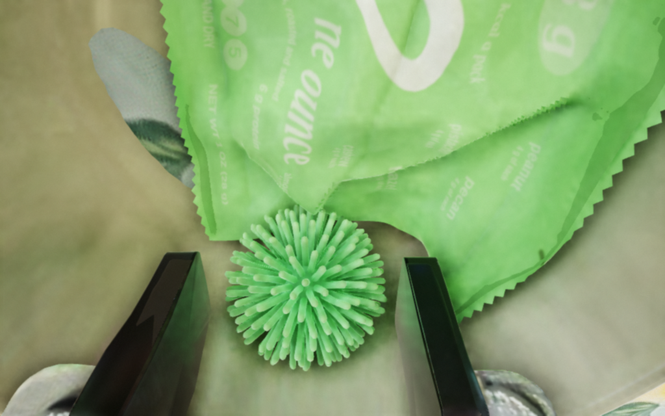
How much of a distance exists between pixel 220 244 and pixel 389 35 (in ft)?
0.243

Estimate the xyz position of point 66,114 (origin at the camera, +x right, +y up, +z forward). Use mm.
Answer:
(-59, 21, 89)

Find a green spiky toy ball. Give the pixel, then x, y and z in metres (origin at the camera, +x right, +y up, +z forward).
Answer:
(280,284), at (-0.012, -0.017, 0.089)

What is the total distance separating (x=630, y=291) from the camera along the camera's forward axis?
75mm

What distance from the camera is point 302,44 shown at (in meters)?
0.071

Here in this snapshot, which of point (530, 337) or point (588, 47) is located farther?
point (530, 337)

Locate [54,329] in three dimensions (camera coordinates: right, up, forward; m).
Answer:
(-0.058, -0.025, 0.083)

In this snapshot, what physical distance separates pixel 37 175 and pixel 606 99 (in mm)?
111

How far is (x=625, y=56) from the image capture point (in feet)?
0.206

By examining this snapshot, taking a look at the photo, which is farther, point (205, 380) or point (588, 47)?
point (205, 380)

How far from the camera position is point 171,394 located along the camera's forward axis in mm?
72

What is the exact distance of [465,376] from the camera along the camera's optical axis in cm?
6.1

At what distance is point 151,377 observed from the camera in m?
0.064

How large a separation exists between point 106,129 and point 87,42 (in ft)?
0.063

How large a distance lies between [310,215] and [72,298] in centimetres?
5.5

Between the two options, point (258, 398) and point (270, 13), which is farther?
point (258, 398)

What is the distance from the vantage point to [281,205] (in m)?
0.101

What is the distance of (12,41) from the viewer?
0.250 ft
